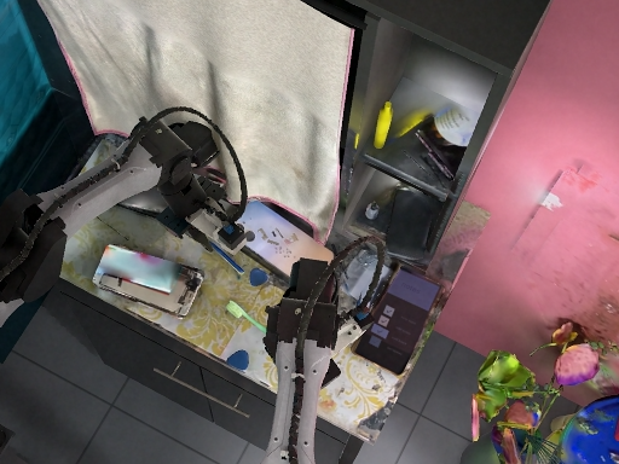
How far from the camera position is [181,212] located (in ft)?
5.220

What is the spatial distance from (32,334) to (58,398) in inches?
6.32

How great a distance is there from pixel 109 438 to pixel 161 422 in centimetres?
11.6

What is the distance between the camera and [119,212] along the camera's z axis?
1.716 metres

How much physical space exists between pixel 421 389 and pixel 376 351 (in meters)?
0.756

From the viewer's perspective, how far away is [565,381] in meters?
1.922

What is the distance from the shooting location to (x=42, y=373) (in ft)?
7.693

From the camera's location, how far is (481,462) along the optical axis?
2.131m

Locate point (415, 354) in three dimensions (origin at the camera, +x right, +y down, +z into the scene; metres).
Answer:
(0.165, 0.191, 1.653)

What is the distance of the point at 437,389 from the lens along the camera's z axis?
2367 mm

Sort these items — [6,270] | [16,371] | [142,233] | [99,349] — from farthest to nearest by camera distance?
[16,371] → [99,349] → [142,233] → [6,270]

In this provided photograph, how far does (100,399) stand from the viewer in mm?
2330

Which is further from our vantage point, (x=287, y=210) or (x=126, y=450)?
(x=126, y=450)

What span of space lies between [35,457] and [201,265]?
842 mm

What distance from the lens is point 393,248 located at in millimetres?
1657

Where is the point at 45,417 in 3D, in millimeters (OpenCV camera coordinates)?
(-575, 404, 2312)

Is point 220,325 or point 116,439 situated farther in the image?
point 116,439
